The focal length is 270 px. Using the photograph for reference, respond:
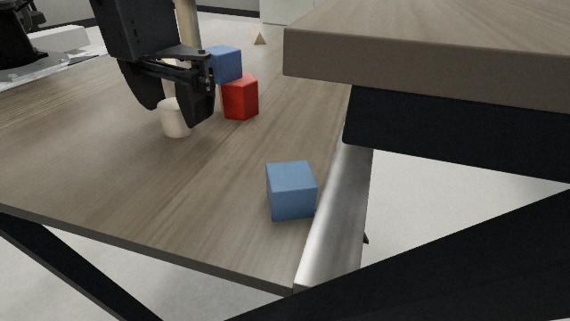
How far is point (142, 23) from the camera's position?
18.5 centimetres

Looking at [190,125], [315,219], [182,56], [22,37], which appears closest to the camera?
[315,219]

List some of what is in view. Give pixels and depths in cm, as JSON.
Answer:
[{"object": "blue cube", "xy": [291, 185], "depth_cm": 16.9}, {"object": "red block", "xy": [242, 93], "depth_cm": 26.8}, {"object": "wooden triangular wedge", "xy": [258, 38], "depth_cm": 51.8}]

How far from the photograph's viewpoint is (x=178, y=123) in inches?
9.79

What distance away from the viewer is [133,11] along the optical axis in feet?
0.580

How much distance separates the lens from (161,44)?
203mm

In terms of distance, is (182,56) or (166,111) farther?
(166,111)

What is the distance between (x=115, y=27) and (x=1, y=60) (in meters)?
0.356

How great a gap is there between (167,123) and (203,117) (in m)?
0.033

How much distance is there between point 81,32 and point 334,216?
749mm

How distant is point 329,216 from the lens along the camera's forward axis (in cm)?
17.9

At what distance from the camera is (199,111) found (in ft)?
0.788

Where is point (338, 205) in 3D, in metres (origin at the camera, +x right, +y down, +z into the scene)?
(0.038, 0.032, 0.187)

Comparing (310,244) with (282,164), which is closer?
(310,244)

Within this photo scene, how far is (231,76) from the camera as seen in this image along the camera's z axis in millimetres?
267

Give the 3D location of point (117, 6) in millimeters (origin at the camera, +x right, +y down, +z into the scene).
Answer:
(-106, -97, 168)

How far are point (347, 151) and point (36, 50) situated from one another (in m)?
0.514

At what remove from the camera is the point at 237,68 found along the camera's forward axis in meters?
0.269
